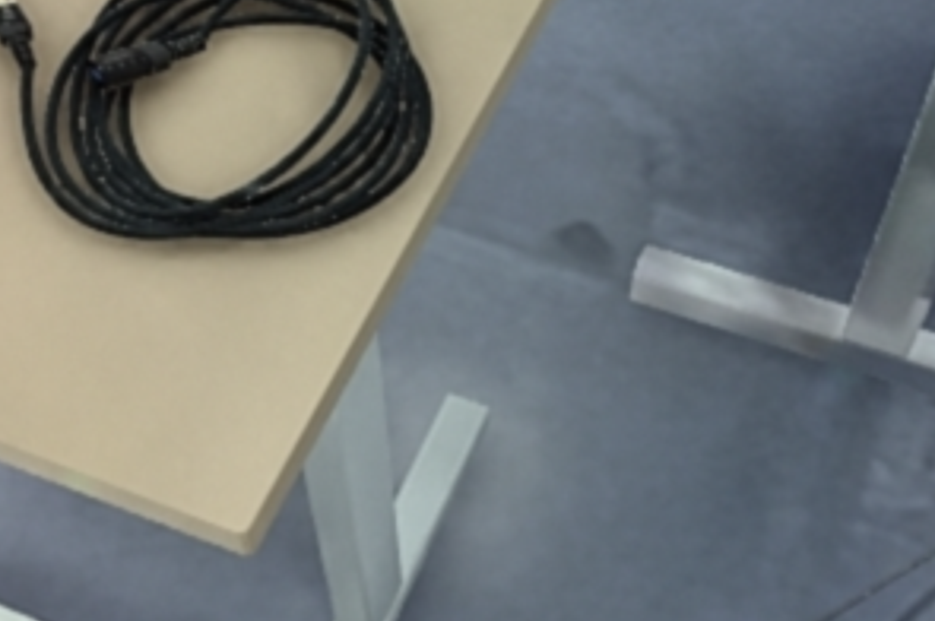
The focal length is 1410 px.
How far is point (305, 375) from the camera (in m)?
0.508
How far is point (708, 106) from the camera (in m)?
1.759
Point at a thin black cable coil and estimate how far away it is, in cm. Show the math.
Pixel: (175, 210)
Opposite edges: (25, 142), (411, 51)
Size in pixels = √((411 − 25)² + (142 − 51)²) = 397 px
Physical size ≈ 15.8 cm
Distance from the camera = focal length × physical size ÷ size in pixels = 1410 × 15.8 ÷ 397 = 56.1 cm
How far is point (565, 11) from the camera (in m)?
1.853
